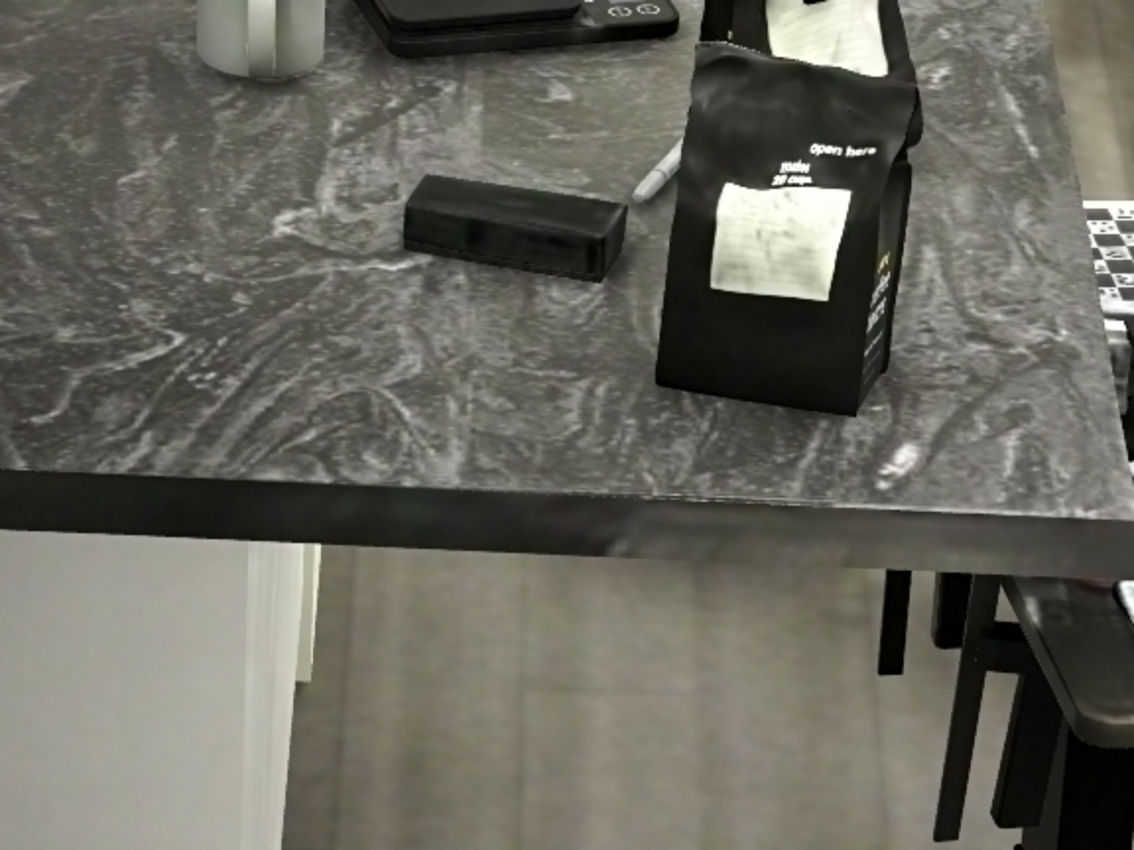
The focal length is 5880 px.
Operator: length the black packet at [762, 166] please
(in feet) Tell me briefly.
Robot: I'd guess 0.7 ft.
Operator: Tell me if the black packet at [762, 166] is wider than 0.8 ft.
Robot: no
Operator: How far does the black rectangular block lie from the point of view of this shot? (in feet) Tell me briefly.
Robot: Looks like 11.3 ft.
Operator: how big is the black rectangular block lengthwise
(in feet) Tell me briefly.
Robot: It measures roughly 0.4 ft.
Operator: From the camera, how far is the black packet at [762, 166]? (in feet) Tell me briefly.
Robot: Depth: 10.8 ft.
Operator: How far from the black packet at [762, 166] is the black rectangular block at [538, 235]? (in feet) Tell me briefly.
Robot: Around 0.7 ft, point to point.
